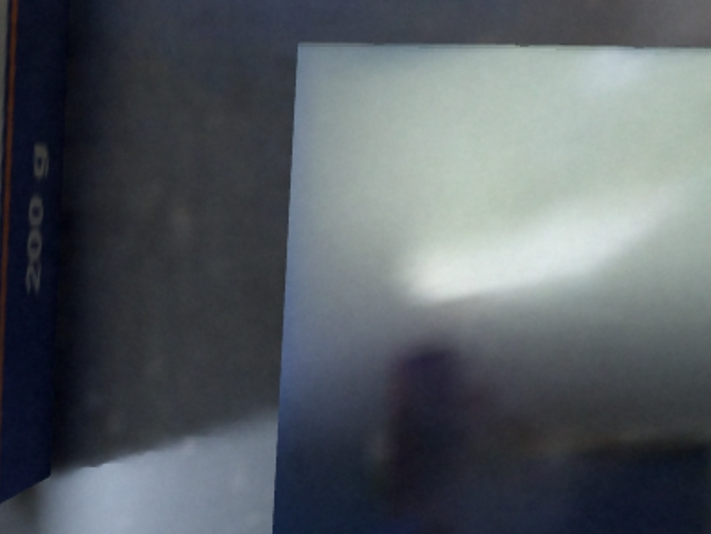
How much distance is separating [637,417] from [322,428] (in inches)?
1.22

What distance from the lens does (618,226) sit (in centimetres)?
13.5

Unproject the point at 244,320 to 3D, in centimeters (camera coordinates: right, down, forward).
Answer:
(-2.3, 1.1, 28.7)

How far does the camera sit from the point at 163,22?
0.944ft

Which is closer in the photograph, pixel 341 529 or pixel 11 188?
pixel 341 529

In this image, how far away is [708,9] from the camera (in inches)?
11.02

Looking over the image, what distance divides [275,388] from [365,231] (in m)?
0.154

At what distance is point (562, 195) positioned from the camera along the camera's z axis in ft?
0.443

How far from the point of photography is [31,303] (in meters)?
0.271

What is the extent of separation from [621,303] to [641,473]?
0.017 m

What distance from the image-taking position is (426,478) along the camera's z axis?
0.447 ft

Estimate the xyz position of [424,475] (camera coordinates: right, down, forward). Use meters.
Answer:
(0.007, 0.021, 0.136)

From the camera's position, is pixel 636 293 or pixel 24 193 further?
pixel 24 193

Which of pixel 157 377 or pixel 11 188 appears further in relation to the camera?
pixel 157 377

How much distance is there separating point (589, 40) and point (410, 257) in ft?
0.518

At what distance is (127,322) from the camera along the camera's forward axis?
28.9cm

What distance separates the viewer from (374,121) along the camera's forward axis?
0.136m
